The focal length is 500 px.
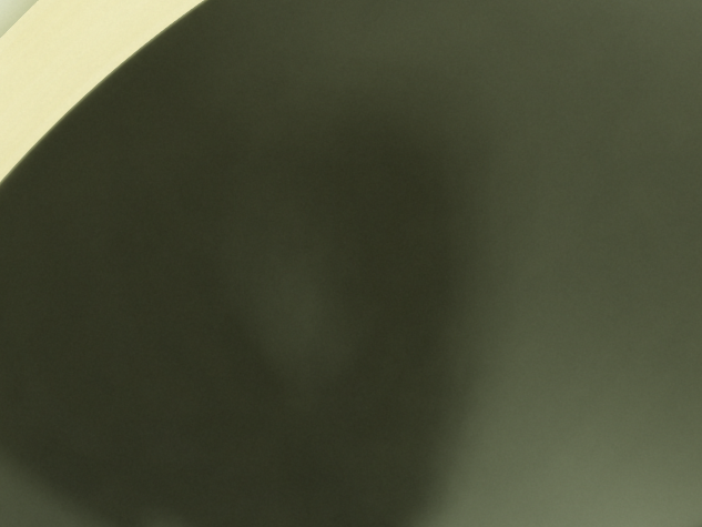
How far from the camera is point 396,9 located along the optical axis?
0.071 m

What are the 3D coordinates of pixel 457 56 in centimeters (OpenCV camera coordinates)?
(1.6, -3.2, 7.2)

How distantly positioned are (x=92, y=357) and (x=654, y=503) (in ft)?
0.356

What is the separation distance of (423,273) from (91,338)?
5.7cm

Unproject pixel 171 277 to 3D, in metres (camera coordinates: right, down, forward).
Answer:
(-0.029, 0.002, 0.076)

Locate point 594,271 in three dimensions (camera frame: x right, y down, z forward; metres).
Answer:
(0.039, 0.001, 0.074)

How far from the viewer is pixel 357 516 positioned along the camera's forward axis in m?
0.079

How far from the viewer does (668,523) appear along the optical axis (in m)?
0.078

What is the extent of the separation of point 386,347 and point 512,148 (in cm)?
3.7

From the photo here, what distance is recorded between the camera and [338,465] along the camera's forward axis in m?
0.078

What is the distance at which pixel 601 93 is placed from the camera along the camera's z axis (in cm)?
7.1

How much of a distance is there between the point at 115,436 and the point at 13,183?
4.8 cm

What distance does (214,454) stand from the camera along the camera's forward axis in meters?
0.078

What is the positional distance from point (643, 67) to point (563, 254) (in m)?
0.037

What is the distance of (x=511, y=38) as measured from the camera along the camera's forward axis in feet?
0.233

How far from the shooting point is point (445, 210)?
0.074 metres

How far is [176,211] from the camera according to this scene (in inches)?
2.95

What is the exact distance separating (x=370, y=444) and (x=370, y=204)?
0.038m
